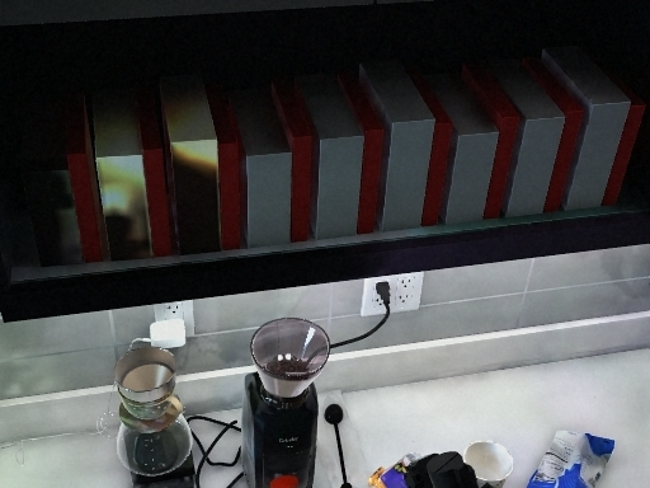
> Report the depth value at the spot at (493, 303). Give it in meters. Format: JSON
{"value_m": 1.79}
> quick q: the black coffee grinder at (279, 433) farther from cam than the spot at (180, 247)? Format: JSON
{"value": true}
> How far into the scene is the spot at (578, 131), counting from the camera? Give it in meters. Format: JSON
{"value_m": 1.19}
